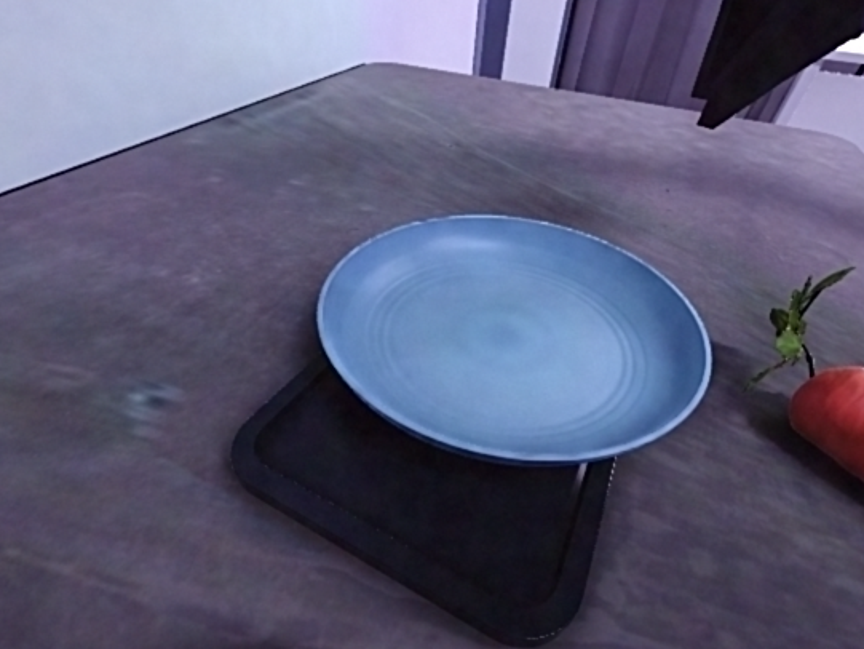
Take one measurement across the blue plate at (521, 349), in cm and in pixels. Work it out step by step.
Physical size: about 19.6 cm
Edges: (321, 341), (709, 341)
Size in pixels = 709 - 321 = 388 px
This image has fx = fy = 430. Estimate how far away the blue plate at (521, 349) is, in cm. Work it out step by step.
Distance = focal length * physical size / size in pixels = 430 * 19.6 / 388 = 21.7 cm
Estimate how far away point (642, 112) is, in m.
0.653
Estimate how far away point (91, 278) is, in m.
0.280
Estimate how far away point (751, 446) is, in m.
0.218
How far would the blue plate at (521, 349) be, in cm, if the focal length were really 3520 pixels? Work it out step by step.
Distance = focal length * physical size / size in pixels = 3520 * 19.6 / 388 = 177.8 cm
